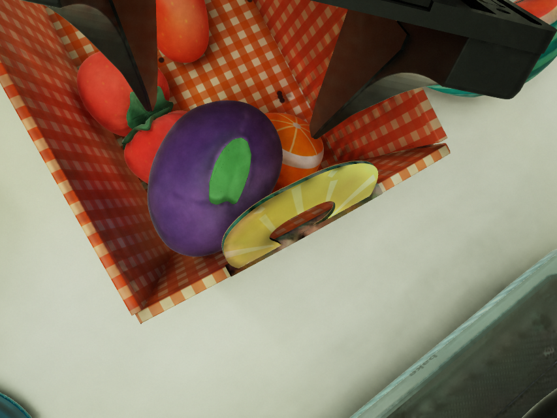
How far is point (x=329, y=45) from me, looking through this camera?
roughly 26.3 centimeters

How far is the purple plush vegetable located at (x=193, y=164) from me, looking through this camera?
roughly 19.9 centimeters

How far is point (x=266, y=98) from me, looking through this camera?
roughly 30.6 centimeters

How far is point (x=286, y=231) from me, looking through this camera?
roughly 21.6 centimeters

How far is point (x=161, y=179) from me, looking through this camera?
roughly 21.0 centimeters

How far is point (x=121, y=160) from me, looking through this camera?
roughly 27.8 centimeters

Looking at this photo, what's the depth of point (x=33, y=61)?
roughly 23.1 centimeters

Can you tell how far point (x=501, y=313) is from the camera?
roughly 26.7 centimeters

